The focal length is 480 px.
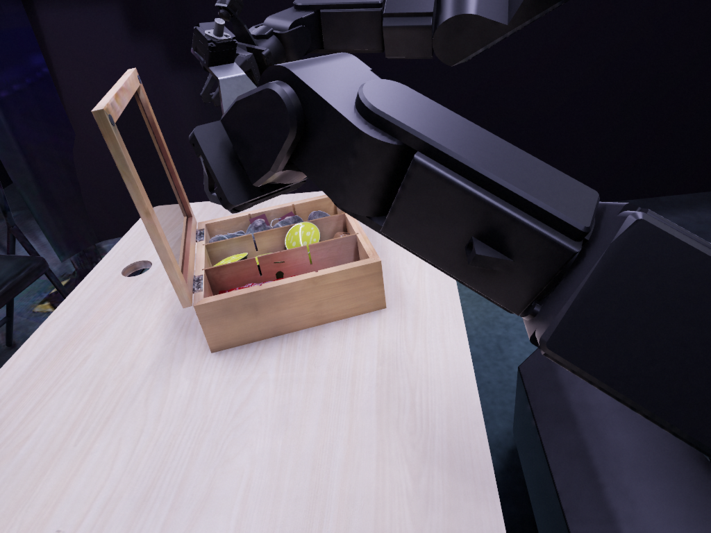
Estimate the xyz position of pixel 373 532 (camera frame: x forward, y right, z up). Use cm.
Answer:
(39.3, 1.4, -21.6)

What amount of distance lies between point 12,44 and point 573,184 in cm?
190.4

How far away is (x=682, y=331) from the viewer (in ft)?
0.727

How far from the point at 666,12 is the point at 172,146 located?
1.691 meters

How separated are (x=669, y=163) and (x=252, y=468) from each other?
1.897 meters

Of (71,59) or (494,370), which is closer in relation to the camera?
(494,370)

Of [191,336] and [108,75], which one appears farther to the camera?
[108,75]

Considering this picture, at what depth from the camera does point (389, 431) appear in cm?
47.4

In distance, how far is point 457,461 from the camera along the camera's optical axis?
0.438 meters

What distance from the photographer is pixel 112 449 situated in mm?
496

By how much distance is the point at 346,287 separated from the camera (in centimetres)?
60.3

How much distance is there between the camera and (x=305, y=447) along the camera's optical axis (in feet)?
1.540

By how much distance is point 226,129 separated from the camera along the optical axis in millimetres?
350

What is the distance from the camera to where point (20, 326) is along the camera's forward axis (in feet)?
5.965

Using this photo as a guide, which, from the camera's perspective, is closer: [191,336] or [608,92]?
[191,336]

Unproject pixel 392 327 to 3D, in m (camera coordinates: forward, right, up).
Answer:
(0.603, 0.046, -0.076)

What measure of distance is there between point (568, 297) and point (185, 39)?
1633 millimetres
